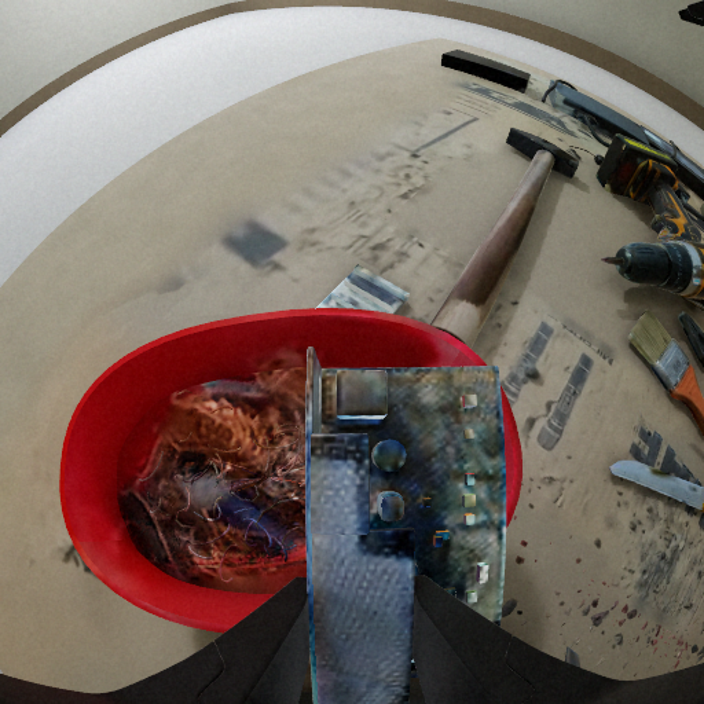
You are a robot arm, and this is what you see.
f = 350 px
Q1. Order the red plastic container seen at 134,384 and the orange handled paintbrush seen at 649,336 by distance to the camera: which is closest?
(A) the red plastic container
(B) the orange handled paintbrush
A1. (A)

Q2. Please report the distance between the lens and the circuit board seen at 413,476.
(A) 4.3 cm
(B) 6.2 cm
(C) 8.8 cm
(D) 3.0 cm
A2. (C)

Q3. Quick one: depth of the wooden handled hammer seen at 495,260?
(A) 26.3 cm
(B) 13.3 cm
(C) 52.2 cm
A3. (A)

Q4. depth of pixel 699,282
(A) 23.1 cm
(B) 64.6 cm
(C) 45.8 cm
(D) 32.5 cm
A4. (A)

